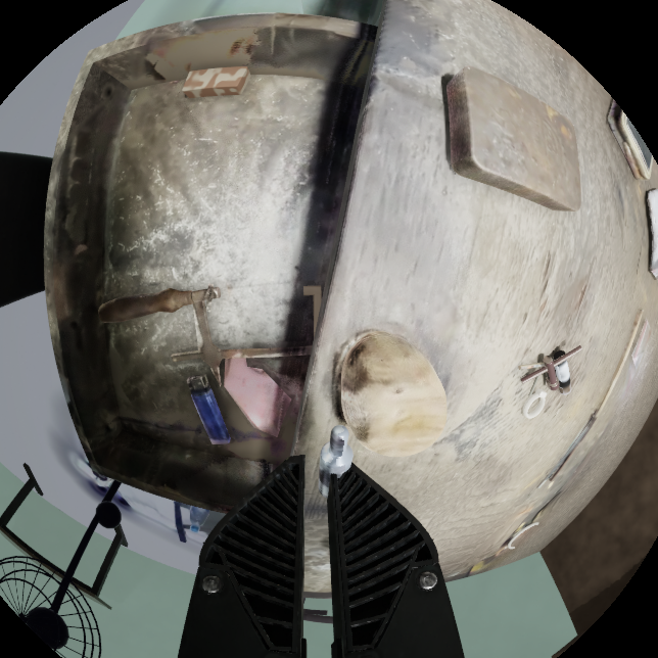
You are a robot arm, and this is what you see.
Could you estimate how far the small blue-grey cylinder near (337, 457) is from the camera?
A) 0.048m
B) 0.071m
B)

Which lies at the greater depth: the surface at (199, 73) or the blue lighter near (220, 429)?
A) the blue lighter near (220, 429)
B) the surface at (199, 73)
A)

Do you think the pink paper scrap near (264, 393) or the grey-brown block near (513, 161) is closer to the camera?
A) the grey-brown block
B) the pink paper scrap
A)

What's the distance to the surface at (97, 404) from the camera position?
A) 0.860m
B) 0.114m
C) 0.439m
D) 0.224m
D)

